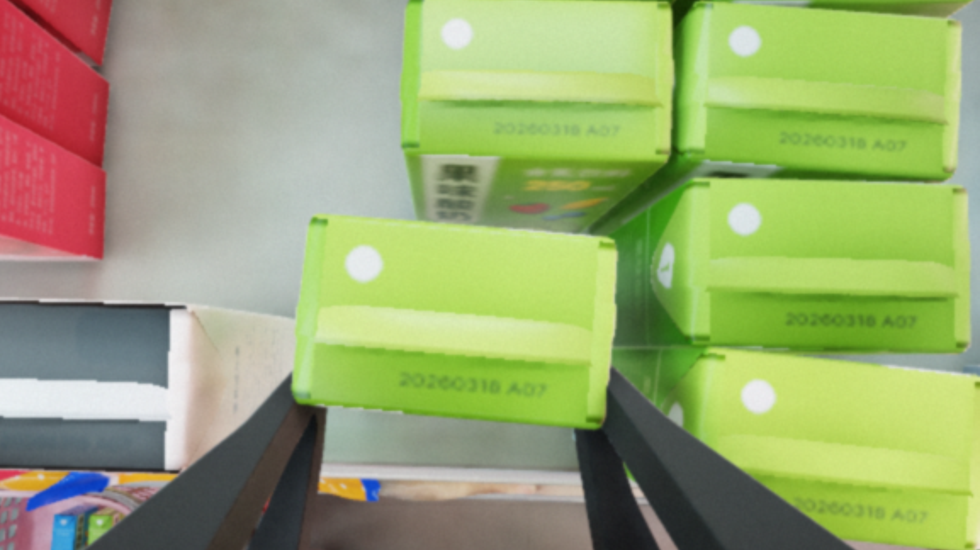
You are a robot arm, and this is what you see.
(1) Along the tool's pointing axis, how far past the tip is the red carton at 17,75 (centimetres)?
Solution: 10.2 cm
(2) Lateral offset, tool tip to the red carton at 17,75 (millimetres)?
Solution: 146 mm to the left
